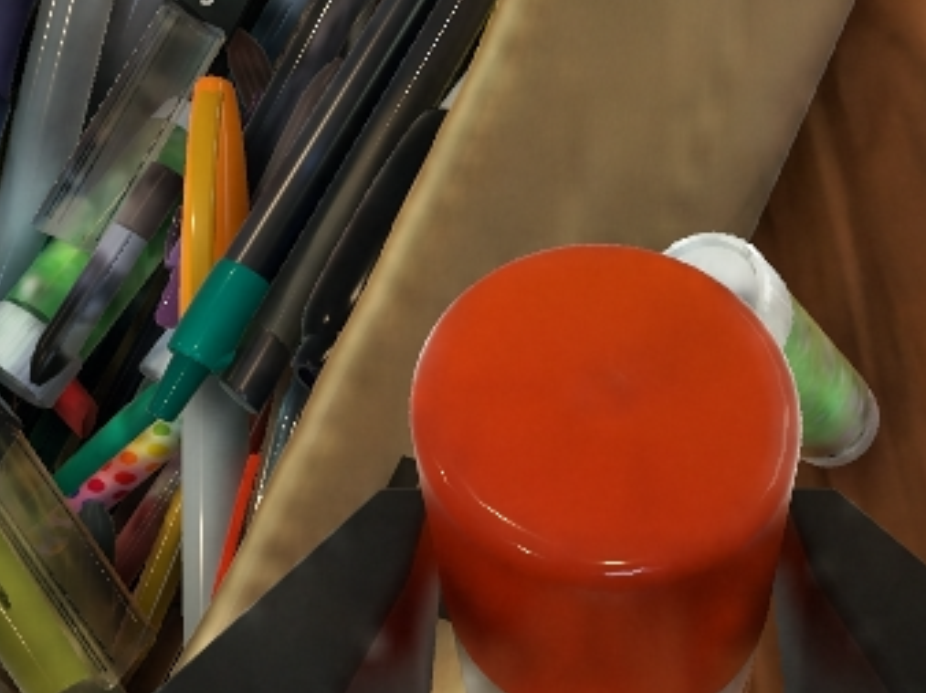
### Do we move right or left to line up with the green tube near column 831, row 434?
right

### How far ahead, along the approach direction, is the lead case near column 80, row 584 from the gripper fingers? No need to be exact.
0.11 m

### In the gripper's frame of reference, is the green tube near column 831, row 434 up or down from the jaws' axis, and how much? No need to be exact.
0.05 m down

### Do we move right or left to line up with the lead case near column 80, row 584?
left

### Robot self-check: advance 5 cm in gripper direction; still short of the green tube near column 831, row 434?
yes

